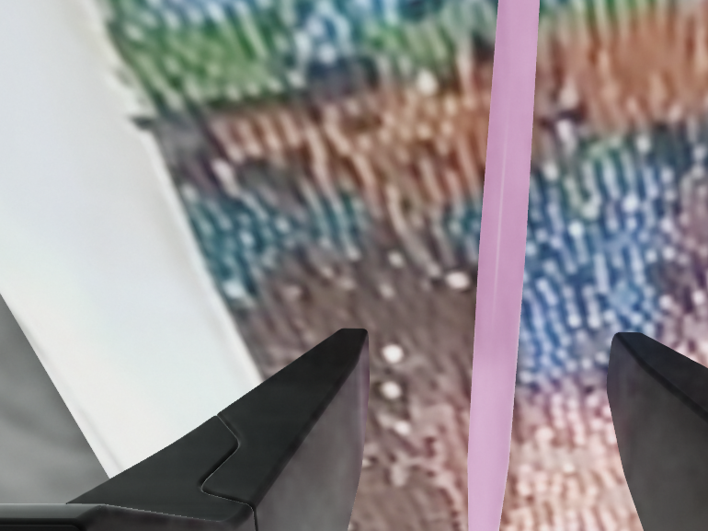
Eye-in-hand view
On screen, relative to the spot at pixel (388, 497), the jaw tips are higher.
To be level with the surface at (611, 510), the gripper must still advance 0.012 m.
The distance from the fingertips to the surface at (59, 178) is 0.070 m.
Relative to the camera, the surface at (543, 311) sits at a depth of 0.121 m.
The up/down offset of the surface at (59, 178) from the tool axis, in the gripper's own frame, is 0.027 m up.
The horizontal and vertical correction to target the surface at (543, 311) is 0.010 m right and 0.003 m up.
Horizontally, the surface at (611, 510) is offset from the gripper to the right.
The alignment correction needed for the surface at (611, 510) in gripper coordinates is 0.025 m right and 0.040 m down.
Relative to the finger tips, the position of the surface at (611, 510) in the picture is lower.
